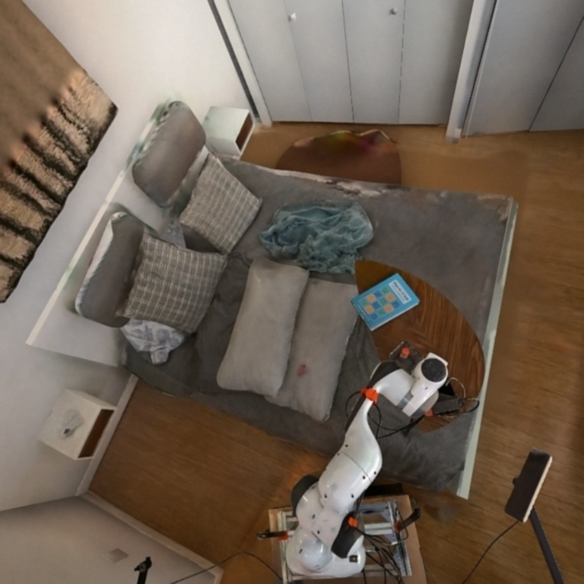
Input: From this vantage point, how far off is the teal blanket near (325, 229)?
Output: Maybe 2.26 meters.
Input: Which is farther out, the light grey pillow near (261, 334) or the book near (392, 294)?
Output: The light grey pillow lies farther out.
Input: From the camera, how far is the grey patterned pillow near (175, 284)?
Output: It's about 2.06 meters away.
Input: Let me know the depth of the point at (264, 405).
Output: It's 2.05 meters away.
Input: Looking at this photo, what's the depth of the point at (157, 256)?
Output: 2.00 meters.
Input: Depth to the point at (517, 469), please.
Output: About 2.08 meters from the camera.
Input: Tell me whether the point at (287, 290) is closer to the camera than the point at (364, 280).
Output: No.
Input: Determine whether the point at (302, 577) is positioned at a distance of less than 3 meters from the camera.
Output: Yes.
